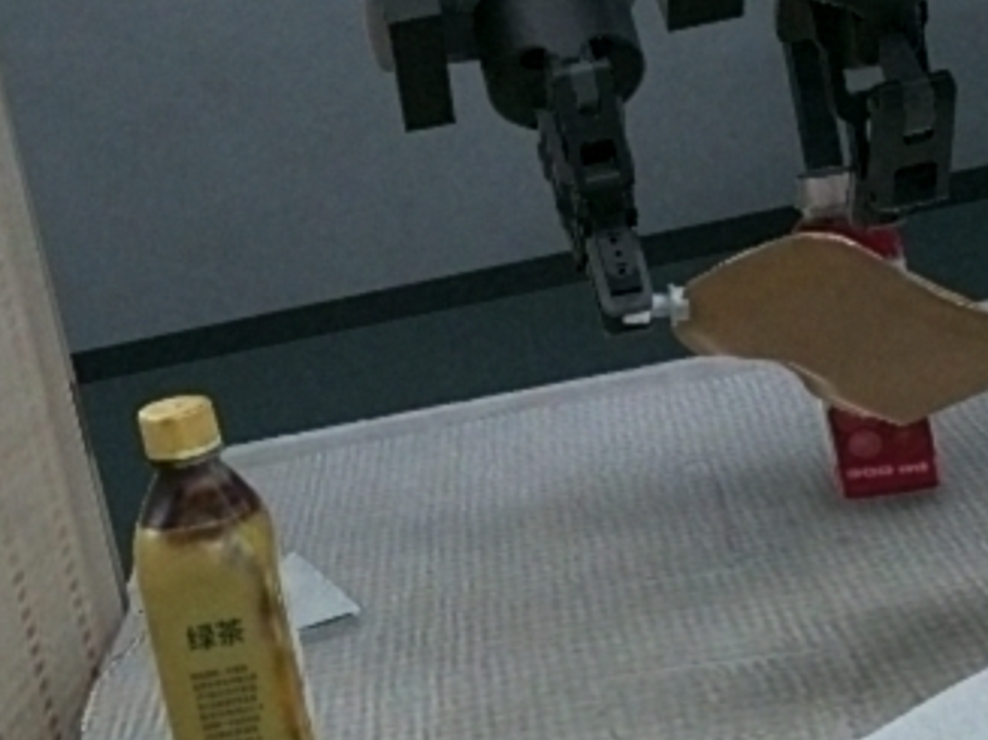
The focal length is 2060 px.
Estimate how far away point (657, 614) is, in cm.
106.2
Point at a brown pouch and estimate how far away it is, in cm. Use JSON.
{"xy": [808, 315], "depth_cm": 87.6}
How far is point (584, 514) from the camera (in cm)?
122.9
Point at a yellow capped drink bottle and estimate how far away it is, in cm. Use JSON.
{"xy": [216, 629], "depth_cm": 84.3}
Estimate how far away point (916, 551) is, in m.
1.069
